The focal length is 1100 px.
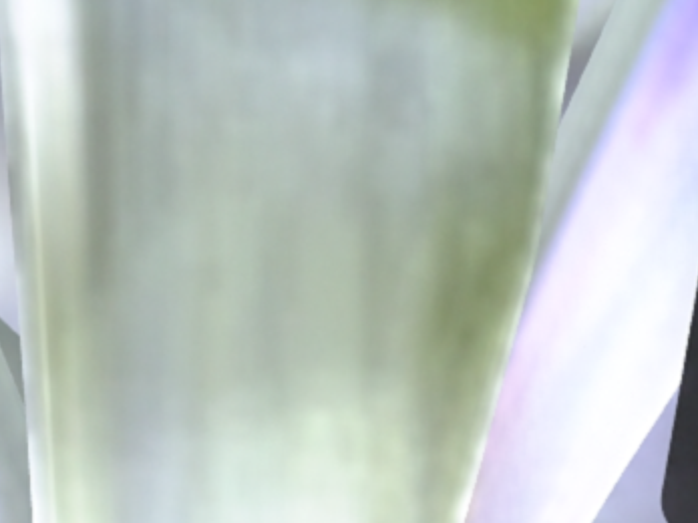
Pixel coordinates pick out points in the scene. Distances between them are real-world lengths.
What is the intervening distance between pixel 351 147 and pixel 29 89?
18 mm

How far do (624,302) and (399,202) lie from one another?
3.9 cm

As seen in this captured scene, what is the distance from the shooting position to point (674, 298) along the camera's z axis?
0.298 feet

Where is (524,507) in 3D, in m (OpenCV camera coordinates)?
(0.016, 0.023, 0.101)

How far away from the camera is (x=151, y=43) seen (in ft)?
0.180

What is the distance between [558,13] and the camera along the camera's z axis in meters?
0.062

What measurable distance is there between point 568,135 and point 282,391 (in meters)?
0.042

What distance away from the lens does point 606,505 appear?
0.160 meters

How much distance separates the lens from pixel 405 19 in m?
0.055

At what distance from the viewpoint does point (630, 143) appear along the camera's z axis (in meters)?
0.087

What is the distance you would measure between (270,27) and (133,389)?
23 mm

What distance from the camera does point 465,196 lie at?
0.199 feet

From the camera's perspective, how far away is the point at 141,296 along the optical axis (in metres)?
0.060

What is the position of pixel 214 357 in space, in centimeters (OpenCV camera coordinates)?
(-0.7, 0.5, 6.1)

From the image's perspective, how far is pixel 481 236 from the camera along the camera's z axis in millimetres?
62

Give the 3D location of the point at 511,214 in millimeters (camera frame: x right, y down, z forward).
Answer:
(9, -3, 63)
